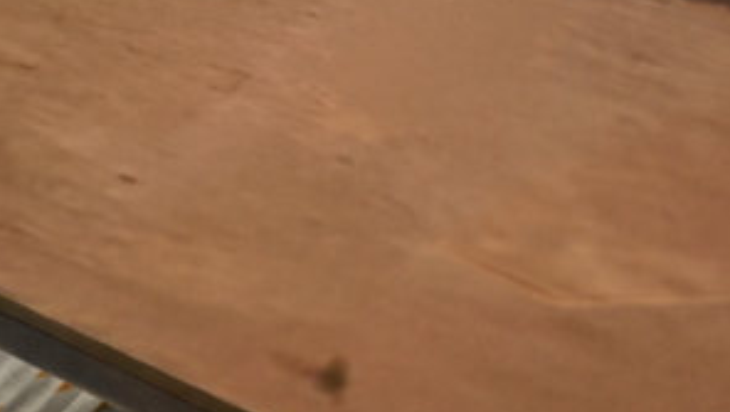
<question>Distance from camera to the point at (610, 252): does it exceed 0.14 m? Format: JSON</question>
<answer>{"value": true}</answer>
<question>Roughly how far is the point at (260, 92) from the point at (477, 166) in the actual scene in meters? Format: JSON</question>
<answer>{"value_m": 0.088}</answer>
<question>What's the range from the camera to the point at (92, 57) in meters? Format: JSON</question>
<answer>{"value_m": 0.395}</answer>
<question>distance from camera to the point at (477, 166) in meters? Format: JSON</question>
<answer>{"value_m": 0.350}</answer>
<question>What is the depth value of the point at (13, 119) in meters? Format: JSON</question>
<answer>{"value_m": 0.367}</answer>
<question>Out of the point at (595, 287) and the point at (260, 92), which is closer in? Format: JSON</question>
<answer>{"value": "point at (595, 287)"}</answer>
